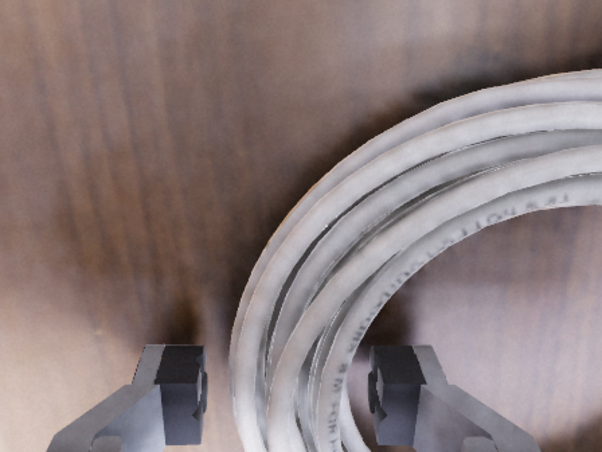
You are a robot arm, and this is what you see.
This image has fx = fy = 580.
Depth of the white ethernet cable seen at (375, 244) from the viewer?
~0.110 m.
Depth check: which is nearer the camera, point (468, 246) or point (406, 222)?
Point (406, 222).
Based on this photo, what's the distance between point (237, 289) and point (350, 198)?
~0.046 m.
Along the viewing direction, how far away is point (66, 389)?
~0.154 m.
